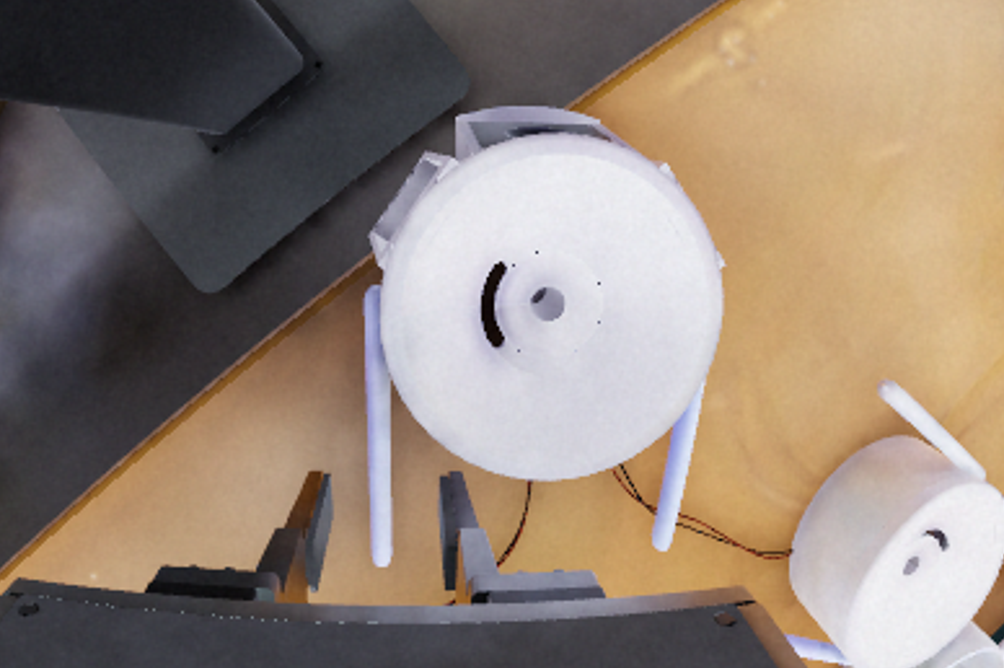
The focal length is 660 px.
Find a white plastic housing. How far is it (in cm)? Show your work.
Location: (570, 319)
Endpoints: (365, 337), (718, 337)
Apparent size = 718 - 365 = 353 px
Physical size ~ 10.1 cm
Depth = focal length * physical size / apparent size = 660 * 10.1 / 353 = 18.9 cm
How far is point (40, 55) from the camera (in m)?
0.32
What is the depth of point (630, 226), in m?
0.17
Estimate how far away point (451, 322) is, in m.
0.18
